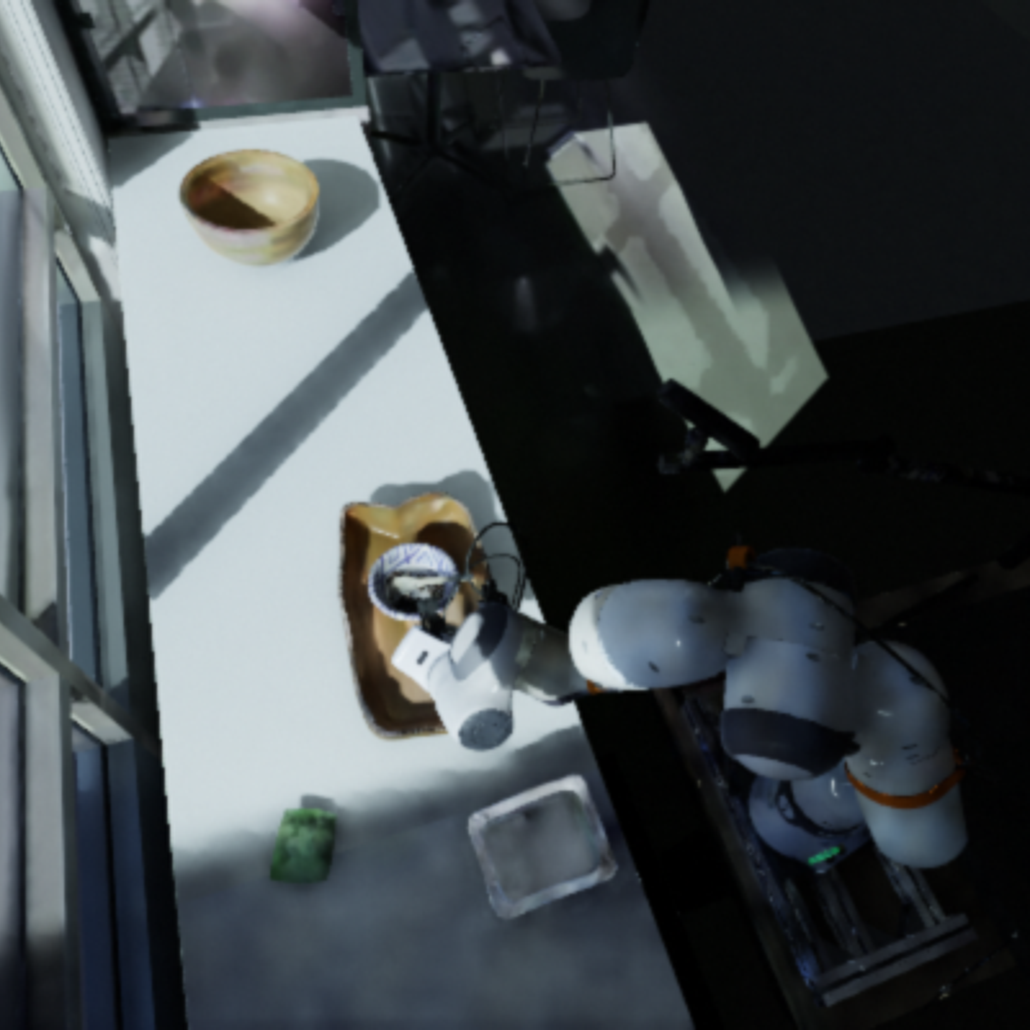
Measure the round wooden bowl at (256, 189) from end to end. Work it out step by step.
Actual span ≈ 28.3 cm
Endpoints: (183, 208), (318, 208)
Apparent span = 318 - 183 = 135 px
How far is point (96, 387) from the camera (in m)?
1.91
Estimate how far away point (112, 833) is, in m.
1.39
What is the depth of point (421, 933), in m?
1.10
